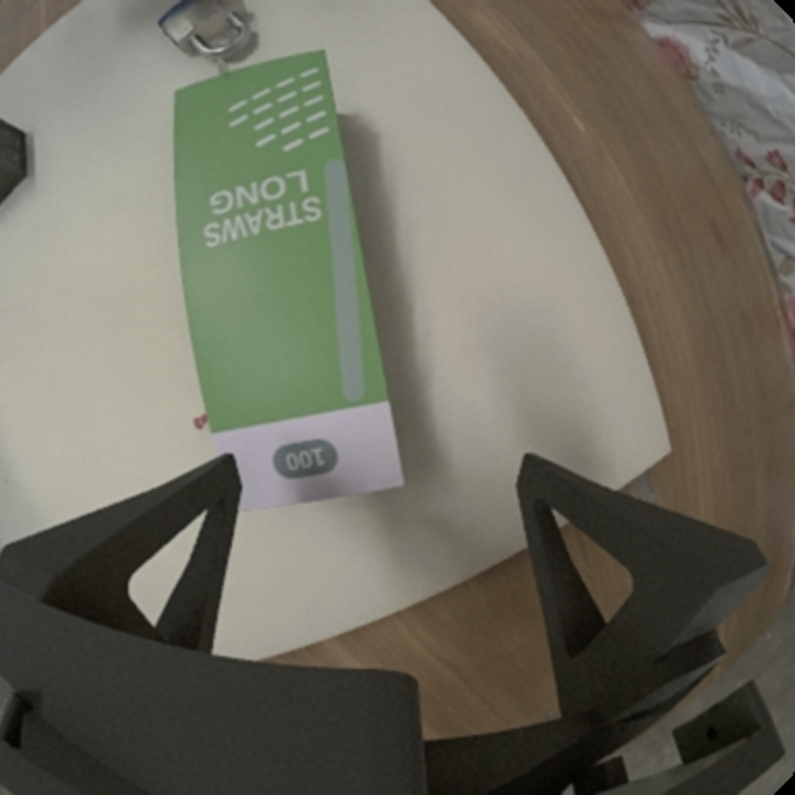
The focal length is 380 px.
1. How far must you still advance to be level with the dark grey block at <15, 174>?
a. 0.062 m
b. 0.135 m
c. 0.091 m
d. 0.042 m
b. 0.135 m
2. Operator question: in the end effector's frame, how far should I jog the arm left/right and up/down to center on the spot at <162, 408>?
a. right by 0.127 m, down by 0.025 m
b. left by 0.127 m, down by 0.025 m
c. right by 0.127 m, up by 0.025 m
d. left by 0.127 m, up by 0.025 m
b. left by 0.127 m, down by 0.025 m
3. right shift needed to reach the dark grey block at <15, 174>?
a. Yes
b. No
b. No
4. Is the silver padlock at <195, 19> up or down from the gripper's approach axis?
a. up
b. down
a. up
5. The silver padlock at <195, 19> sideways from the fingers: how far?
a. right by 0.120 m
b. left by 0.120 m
b. left by 0.120 m
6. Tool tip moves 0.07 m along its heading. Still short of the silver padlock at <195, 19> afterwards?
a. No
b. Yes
b. Yes
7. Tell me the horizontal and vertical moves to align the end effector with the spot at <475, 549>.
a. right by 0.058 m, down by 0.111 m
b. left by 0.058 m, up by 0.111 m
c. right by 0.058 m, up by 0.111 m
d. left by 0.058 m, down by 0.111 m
a. right by 0.058 m, down by 0.111 m
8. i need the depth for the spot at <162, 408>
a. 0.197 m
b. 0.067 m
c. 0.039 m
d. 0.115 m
a. 0.197 m
